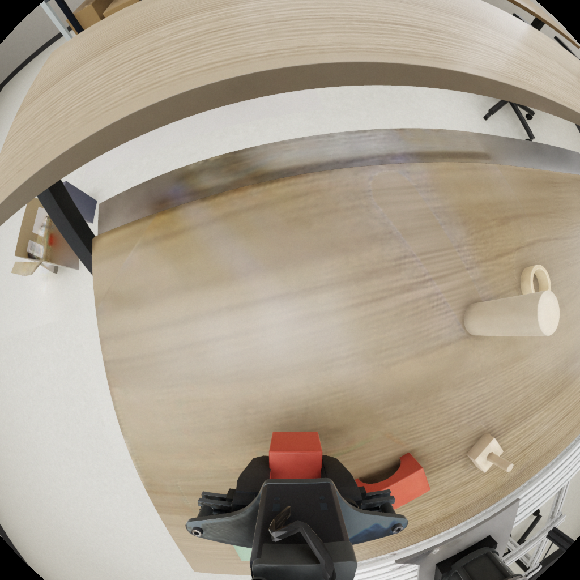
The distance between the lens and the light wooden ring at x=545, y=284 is 18.9 cm.
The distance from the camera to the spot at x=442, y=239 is 20.8 cm.
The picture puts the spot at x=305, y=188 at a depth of 21.5 cm.
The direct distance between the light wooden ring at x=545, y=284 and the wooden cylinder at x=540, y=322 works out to 15.0 cm.
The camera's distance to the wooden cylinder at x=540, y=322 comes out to 10.9 cm.
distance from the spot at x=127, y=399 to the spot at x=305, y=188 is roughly 25.2 cm
